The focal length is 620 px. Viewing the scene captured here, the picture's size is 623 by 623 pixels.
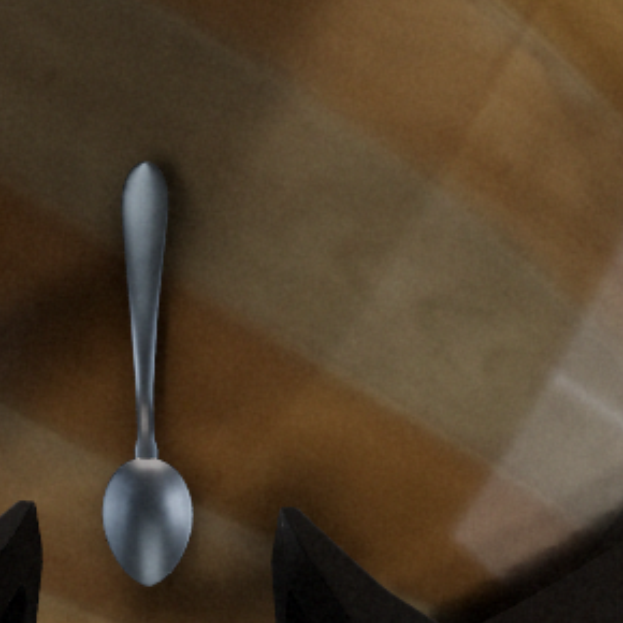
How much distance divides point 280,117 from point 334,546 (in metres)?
0.127

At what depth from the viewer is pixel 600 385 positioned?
0.226m

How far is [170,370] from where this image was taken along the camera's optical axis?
18.6 cm

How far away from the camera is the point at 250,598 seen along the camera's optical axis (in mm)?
217

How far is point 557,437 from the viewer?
0.746ft

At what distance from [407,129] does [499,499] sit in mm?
143

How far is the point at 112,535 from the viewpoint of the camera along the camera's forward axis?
0.613ft

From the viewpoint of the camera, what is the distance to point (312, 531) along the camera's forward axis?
0.298 feet

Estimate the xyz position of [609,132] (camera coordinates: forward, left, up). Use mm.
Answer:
(199, -108, 64)

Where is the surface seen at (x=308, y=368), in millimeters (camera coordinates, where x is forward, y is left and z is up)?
(196, 1, -18)

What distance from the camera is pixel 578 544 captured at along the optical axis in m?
0.248

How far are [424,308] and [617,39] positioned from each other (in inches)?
4.83

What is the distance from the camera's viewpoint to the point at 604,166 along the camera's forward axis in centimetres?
20.2
